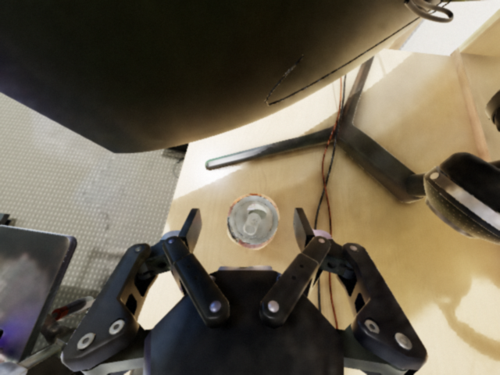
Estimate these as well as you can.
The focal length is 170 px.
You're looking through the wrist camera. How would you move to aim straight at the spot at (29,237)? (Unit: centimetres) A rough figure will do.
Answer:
left 41; down 13
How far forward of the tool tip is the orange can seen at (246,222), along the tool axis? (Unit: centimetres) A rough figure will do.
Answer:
1
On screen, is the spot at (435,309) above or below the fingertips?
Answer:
below
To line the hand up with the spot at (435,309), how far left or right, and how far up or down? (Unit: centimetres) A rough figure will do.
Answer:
right 29; down 19
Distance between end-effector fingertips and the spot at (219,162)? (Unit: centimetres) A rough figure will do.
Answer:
18
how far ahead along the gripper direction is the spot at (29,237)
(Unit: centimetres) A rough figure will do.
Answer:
10
